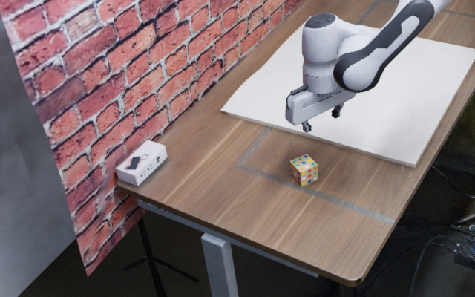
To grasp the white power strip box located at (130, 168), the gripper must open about 0.08 m.
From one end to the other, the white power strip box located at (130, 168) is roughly 0.15 m.
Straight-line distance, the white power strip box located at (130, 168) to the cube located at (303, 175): 0.47 m.
